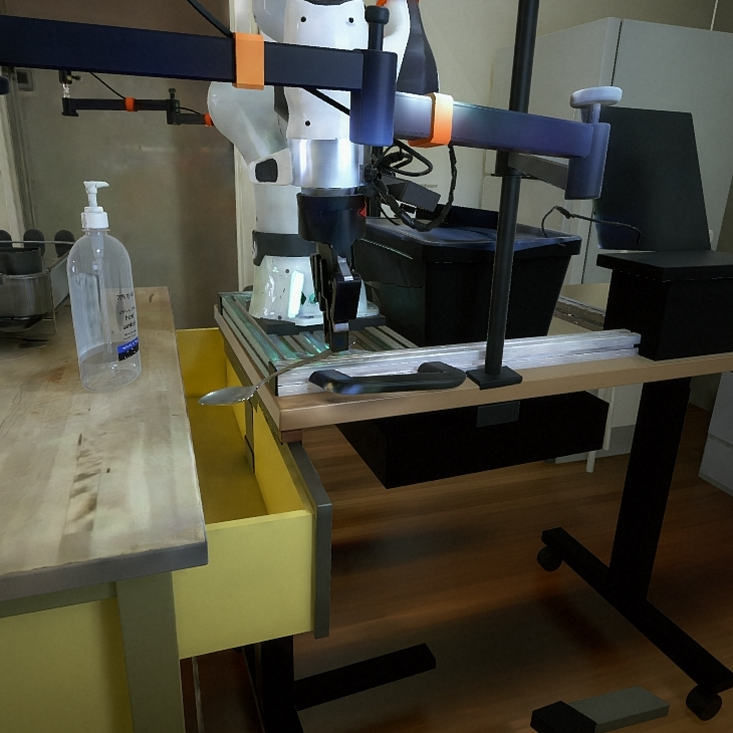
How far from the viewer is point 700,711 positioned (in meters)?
1.405

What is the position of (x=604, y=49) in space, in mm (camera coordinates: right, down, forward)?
(807, -1072, 2069)

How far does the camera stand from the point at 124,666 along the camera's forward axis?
0.630m

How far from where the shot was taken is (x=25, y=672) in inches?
23.46

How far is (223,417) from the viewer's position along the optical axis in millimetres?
1298

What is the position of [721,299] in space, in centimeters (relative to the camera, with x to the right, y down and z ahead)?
(60.1, -11.3, 103.4)

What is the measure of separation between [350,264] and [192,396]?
2.844 feet

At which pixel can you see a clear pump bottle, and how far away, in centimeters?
(91, 274), 76.1 centimeters

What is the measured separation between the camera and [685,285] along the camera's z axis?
99.2 centimetres

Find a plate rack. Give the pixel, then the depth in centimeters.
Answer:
[27,300], 94.7 centimeters

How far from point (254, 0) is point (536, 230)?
586mm

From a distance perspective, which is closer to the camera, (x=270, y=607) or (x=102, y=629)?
(x=102, y=629)

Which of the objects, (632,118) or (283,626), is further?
(632,118)

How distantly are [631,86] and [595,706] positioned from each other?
76.92 inches

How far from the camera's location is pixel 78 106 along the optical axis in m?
1.317

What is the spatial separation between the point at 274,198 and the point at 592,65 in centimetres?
168.7

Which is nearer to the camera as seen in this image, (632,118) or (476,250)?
(476,250)

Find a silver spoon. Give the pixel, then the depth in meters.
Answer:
(210, 399), 0.702 meters

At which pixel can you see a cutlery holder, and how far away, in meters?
[19, 255], 0.929 meters

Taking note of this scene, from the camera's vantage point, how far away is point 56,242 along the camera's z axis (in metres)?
1.245

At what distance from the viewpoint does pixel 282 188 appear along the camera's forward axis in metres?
0.945
